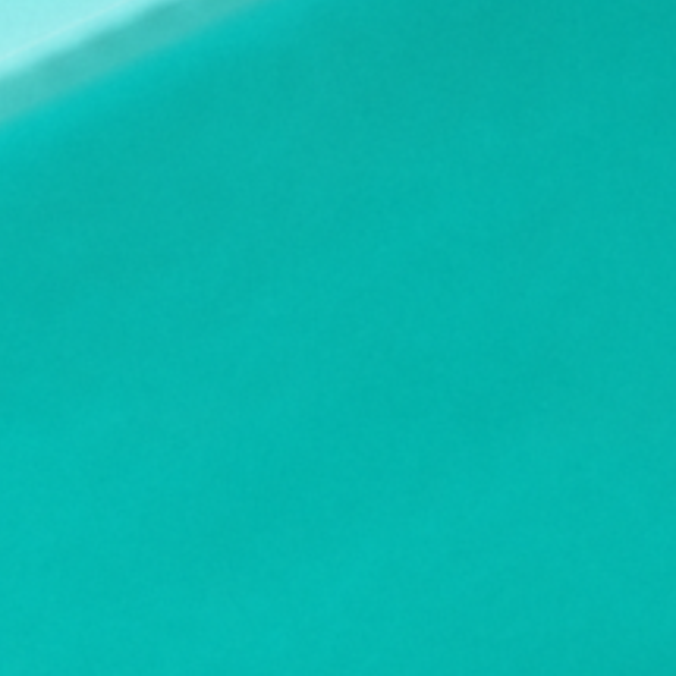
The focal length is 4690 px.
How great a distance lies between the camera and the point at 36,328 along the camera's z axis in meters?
0.329

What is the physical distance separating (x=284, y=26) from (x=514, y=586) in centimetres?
7.2

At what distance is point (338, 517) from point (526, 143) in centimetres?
3.5

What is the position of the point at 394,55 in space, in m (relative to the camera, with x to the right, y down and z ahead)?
(0.004, -0.020, 0.333)

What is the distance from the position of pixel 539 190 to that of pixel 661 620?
2.27 inches

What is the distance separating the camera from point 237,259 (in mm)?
336

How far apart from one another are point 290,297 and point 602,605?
0.193 ft

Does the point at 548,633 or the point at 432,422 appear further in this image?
the point at 548,633

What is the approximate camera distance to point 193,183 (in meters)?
0.329

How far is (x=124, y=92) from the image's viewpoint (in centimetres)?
31.9

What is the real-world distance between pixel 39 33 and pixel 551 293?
2.41 inches

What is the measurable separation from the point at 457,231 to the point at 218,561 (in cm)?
3.2

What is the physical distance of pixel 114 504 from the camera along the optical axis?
0.346m

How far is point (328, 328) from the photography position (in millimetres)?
347

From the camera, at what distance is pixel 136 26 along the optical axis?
0.316 metres

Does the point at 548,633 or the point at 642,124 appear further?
the point at 548,633

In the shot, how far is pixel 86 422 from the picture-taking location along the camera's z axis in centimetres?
33.8

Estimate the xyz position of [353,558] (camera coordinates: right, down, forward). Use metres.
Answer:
(0.001, 0.017, 0.366)

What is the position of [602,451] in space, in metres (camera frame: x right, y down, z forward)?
(0.021, 0.009, 0.376)

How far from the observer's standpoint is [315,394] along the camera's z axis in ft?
1.152
